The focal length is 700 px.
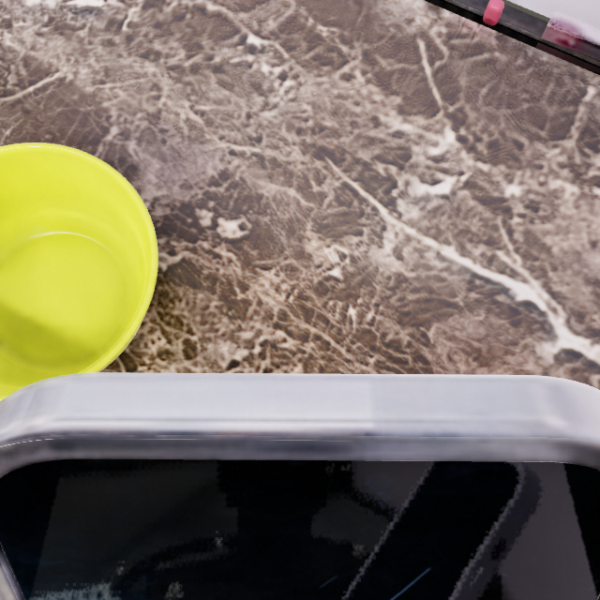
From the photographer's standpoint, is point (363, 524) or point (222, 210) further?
point (222, 210)

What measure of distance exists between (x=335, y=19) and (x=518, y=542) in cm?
36.0

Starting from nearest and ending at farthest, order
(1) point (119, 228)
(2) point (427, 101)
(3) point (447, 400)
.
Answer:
(3) point (447, 400) < (1) point (119, 228) < (2) point (427, 101)

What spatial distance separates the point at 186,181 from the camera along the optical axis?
36.0 centimetres

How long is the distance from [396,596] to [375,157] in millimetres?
302

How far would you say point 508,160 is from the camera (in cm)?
36.4

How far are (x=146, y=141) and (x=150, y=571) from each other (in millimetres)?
314

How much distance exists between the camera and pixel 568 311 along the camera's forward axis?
34.1 cm

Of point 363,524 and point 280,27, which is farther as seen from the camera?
point 280,27

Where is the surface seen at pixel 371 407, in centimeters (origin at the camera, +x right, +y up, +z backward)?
(0.7, -1.0, -6.9)

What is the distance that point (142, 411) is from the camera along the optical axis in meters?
0.068

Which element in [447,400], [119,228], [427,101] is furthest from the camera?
[427,101]

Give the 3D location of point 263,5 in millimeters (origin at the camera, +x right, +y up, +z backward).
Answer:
(-20, 164, -391)

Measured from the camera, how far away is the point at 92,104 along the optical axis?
37.2 centimetres

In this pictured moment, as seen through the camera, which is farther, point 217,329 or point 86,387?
point 217,329

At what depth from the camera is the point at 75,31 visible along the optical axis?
1.264 feet

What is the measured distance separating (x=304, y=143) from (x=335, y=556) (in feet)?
1.010

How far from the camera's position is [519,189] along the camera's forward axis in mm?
359

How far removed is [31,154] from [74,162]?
19 mm

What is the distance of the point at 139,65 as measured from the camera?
379 millimetres

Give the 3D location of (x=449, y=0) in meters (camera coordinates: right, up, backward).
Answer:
(0.089, 0.179, -0.420)

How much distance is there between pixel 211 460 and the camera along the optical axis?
69 mm

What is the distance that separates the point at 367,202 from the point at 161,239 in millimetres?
105
